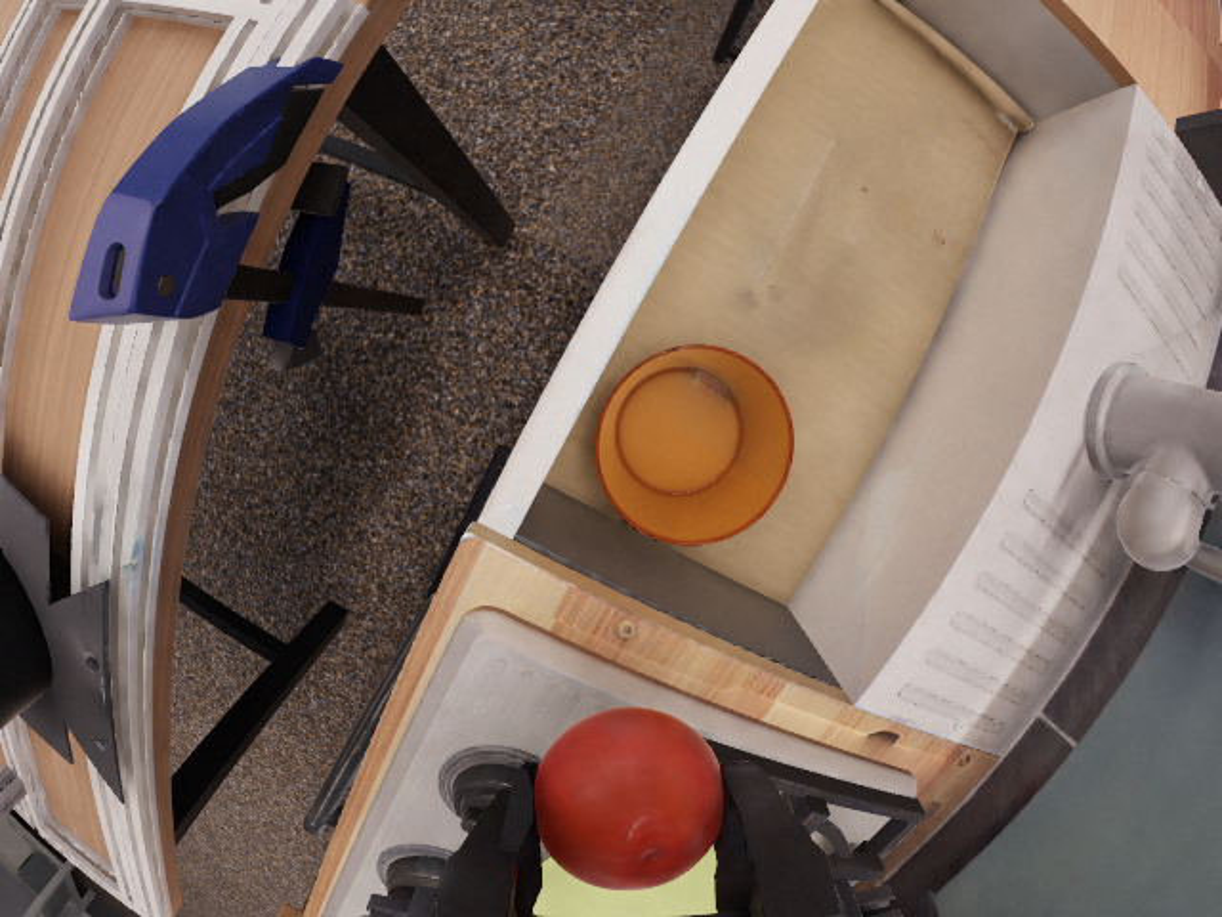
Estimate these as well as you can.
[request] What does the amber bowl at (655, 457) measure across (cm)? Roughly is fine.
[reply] around 8 centimeters
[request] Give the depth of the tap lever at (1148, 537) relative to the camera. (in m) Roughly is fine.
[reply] around 0.13 meters
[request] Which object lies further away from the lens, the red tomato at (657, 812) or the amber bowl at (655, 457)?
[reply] the amber bowl
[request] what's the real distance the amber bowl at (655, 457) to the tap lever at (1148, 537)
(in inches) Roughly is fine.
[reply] around 8 inches
